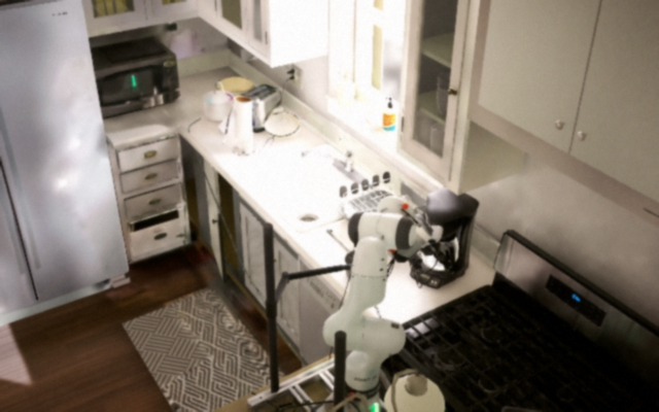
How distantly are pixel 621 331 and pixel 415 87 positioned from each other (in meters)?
1.109

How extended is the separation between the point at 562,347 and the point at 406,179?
3.777 feet

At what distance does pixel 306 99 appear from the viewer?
13.861 feet

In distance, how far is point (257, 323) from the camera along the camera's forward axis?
4.198 meters

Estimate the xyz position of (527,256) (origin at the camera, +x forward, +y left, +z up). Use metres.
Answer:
(2.820, -0.737, -0.190)

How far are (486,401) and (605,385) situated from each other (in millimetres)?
447

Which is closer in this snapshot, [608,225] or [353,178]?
[608,225]

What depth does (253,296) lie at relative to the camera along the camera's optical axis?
422.7cm

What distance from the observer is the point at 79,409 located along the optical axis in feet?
12.066

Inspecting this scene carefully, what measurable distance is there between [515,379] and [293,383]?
2.533ft

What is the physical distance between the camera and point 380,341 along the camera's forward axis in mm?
2300

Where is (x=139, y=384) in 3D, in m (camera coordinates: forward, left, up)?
(3.815, 0.956, -0.899)

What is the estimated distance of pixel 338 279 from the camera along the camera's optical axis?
3.091 metres

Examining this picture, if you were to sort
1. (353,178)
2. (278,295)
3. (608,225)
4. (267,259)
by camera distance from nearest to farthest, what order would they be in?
(267,259)
(278,295)
(608,225)
(353,178)

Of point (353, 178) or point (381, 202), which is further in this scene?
point (353, 178)

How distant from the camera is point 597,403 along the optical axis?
258.7 cm

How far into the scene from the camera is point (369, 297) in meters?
2.289
